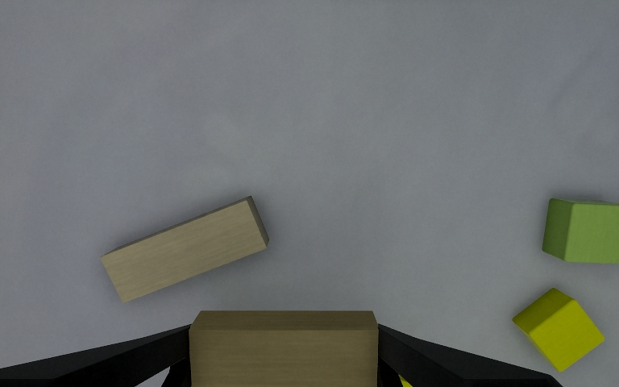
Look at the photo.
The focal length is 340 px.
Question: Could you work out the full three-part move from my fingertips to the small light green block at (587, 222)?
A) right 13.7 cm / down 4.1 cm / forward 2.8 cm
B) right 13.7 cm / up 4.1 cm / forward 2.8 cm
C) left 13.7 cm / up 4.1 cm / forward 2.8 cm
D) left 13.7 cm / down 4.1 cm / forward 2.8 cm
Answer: B)

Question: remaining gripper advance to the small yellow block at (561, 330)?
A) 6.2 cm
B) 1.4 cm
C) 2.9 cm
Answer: C)

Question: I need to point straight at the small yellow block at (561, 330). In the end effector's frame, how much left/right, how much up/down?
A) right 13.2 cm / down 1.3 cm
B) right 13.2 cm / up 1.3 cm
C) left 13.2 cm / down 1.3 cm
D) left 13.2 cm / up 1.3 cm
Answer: A)

